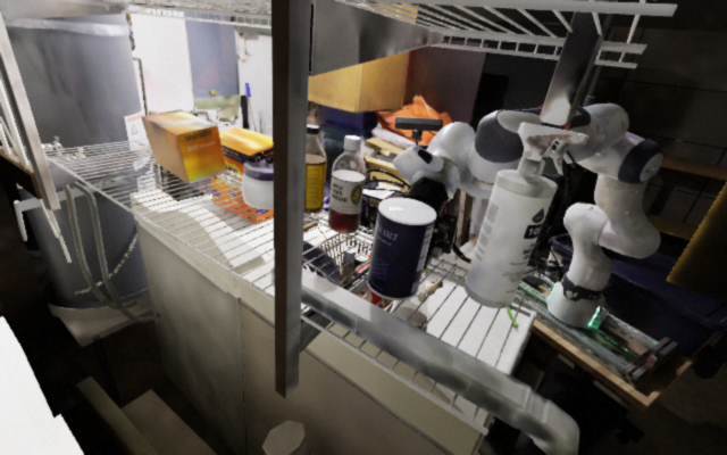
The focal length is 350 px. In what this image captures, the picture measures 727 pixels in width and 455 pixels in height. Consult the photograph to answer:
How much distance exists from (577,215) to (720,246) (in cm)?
100.5

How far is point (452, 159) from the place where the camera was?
25.71 inches

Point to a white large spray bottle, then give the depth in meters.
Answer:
[501, 232], 0.495 meters

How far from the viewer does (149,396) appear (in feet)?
5.231

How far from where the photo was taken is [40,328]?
134.2 cm

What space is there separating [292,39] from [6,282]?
1539 millimetres

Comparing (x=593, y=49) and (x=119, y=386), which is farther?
(x=119, y=386)

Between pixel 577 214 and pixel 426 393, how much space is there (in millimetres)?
946

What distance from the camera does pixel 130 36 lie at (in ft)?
4.370

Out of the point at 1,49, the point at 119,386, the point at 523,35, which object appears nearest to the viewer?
the point at 523,35

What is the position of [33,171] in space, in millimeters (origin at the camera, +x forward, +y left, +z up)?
(902, 861, 147)

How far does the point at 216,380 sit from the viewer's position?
1311 millimetres

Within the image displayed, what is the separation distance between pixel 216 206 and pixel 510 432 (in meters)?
1.521

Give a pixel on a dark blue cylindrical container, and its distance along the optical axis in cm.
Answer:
[392, 273], 51.1 cm

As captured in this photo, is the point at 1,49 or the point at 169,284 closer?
the point at 1,49

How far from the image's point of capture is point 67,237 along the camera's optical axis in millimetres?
1348

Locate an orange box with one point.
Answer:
(178,130)

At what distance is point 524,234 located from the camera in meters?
0.486

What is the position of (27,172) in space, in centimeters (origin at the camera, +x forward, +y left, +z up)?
(89.1, 86.6, 14.2)

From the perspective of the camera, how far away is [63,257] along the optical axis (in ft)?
4.558
